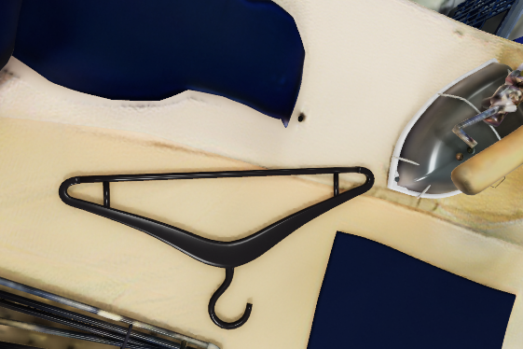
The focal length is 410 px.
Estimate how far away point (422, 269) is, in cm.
52.1
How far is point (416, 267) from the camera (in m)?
0.52
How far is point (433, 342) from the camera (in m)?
0.52
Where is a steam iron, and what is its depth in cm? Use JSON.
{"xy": [457, 151], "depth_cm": 48.6}
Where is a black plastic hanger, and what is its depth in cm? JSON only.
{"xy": [225, 250], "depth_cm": 47.5}
